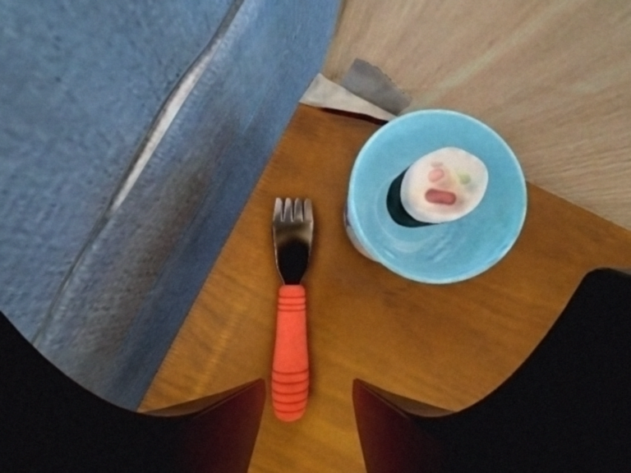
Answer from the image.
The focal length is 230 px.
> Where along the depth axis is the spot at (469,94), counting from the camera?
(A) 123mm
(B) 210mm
(A)
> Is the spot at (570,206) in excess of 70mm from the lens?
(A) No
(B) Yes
(B)
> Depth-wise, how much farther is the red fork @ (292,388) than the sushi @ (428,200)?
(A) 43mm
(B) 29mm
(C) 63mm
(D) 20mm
(A)
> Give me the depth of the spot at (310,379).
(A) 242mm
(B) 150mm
(B)
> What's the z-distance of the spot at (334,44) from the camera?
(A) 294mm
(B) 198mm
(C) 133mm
(C)
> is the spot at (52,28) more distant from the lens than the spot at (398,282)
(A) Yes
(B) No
(B)
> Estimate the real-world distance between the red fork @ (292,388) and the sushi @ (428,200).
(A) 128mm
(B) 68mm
(A)
